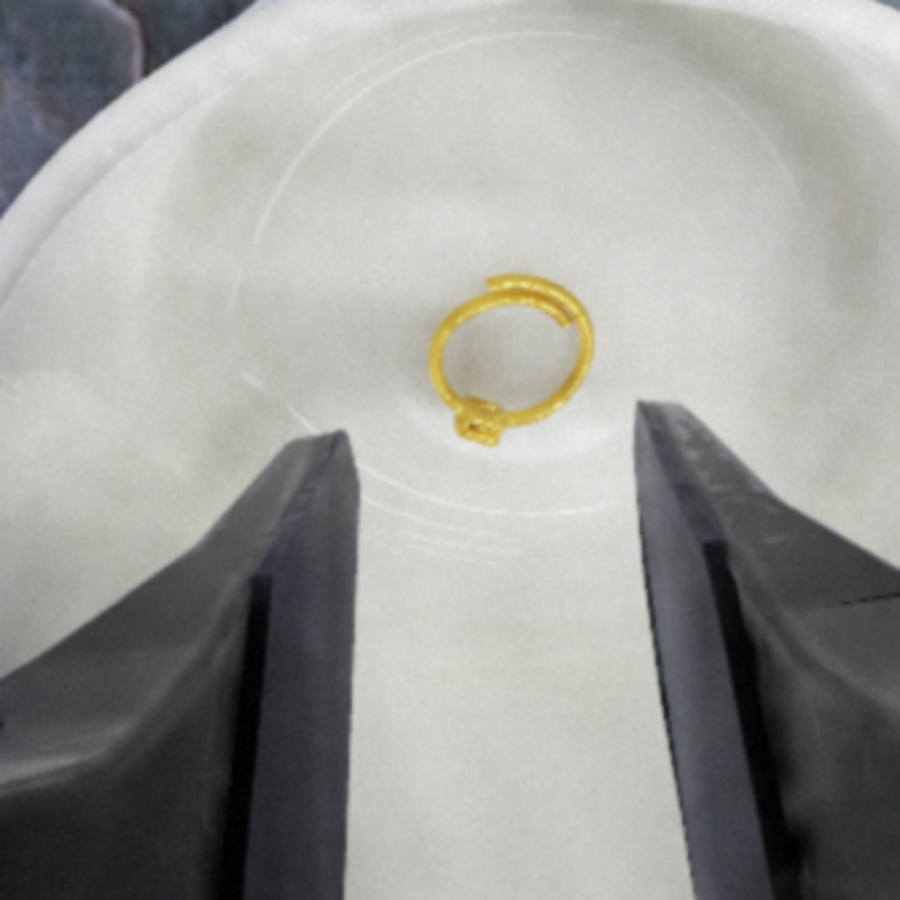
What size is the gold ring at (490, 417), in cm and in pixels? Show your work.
Real size ≈ 2.2 cm
Edges: (451, 409), (574, 295)
Size in pixels = sqrt((574 - 451)^2 + (409 - 295)^2) = 168 px
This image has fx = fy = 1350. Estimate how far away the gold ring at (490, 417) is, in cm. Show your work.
Distance = focal length * real size / size in pixels = 1350 * 2.2 / 168 = 17.7 cm
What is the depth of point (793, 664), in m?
0.08
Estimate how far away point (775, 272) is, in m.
0.17
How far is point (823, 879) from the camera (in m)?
0.08
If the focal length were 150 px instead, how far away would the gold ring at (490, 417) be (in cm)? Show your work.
Distance = focal length * real size / size in pixels = 150 * 2.2 / 168 = 2.0 cm
